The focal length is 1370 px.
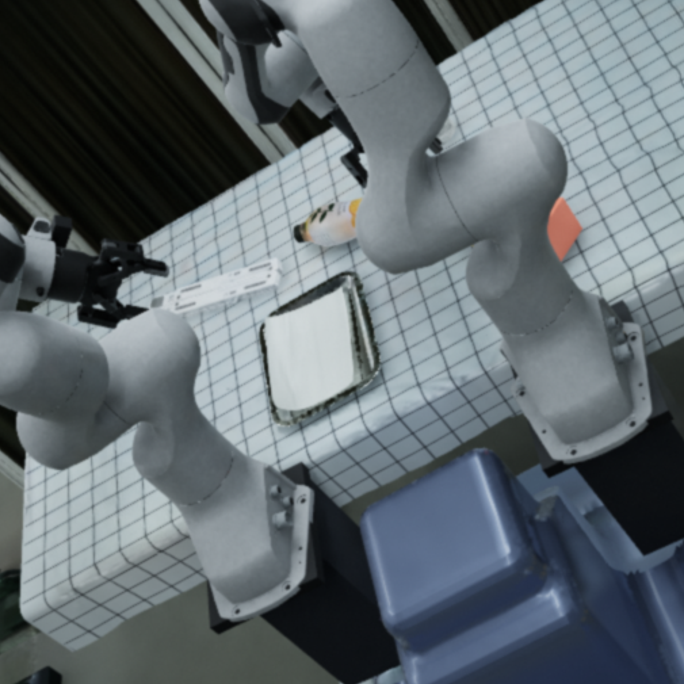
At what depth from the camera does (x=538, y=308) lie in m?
1.628

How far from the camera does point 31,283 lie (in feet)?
6.202

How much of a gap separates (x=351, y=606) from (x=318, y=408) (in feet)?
0.941

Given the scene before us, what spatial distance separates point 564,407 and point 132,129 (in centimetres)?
135.9

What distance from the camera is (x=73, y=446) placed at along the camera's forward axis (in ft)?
5.435

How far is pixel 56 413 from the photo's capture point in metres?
1.526

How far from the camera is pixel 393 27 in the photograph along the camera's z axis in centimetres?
141.3

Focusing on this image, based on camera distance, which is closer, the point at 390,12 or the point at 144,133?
the point at 390,12

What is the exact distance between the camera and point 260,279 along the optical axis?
225.0 cm

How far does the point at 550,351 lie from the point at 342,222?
593 millimetres

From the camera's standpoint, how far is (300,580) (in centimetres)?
179.8

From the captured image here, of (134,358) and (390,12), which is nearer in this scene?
(390,12)

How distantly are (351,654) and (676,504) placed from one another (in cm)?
53.2

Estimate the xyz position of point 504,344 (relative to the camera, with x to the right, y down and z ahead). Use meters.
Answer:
(0.206, 0.003, 1.736)

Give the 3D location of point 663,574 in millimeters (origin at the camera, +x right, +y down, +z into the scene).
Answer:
(459, 333, 1959)

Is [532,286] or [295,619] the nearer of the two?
[532,286]

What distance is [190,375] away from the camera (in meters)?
1.685

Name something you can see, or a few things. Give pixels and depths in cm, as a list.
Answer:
- metallic tray [370,365]: 200.5 cm
- white folded laptop stand [184,306]: 231.7 cm
- white sheet [314,367]: 206.2 cm
